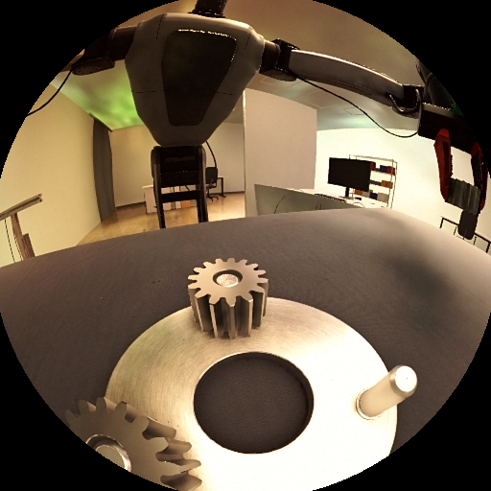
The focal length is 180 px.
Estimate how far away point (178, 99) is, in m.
0.290
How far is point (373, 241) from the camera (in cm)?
22.9
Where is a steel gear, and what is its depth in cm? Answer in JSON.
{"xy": [211, 296], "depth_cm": 7.5}
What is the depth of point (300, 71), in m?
0.275
